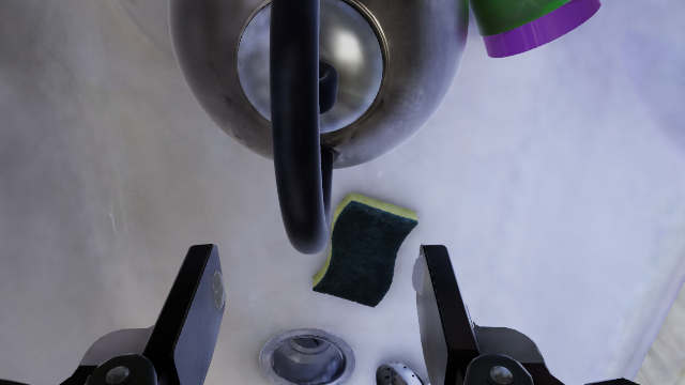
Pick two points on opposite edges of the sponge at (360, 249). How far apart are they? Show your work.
Actual size: about 6.6 cm
Endpoints: (331, 239), (394, 261)
Apparent size = sqrt((394 - 331)^2 + (261 - 239)^2) = 67 px
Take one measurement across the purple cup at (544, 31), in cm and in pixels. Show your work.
Actual size: about 1.6 cm
Endpoints: (539, 17), (549, 41)
Apparent size = sqrt((549 - 539)^2 + (41 - 17)^2) = 26 px
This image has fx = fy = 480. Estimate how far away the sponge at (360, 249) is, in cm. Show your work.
Depth = focal length * actual size / apparent size = 480 * 6.6 / 67 = 47.3 cm
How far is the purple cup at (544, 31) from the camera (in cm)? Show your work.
Depth = focal length * actual size / apparent size = 480 * 1.6 / 26 = 29.5 cm
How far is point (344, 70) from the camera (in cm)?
24.1
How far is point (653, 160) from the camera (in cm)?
29.3
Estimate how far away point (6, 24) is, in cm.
33.2
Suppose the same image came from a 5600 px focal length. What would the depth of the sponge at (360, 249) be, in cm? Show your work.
Depth = focal length * actual size / apparent size = 5600 * 6.6 / 67 = 551.6 cm
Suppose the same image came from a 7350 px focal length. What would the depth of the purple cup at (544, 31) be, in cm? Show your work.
Depth = focal length * actual size / apparent size = 7350 * 1.6 / 26 = 452.3 cm
